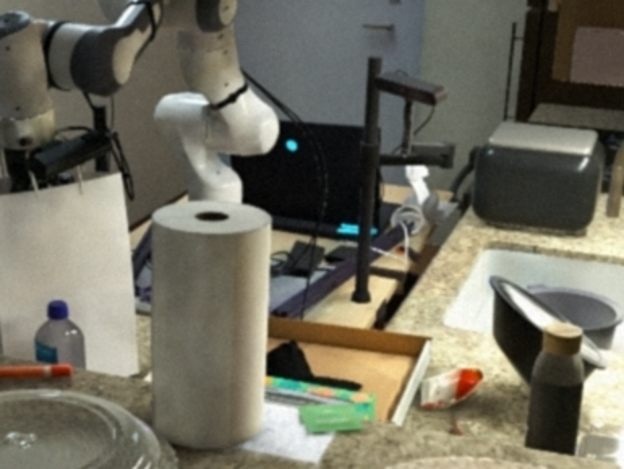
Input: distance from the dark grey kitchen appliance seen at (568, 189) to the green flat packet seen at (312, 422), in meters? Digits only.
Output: 1.32
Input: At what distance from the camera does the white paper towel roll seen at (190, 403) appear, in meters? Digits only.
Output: 1.38
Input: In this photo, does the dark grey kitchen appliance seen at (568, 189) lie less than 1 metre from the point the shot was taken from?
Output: No.
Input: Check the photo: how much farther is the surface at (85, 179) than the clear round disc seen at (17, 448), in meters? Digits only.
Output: 0.47
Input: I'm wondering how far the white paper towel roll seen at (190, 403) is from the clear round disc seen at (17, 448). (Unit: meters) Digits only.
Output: 0.21
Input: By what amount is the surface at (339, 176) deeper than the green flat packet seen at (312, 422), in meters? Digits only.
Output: 1.32
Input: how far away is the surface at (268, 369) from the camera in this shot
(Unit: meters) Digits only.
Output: 1.81
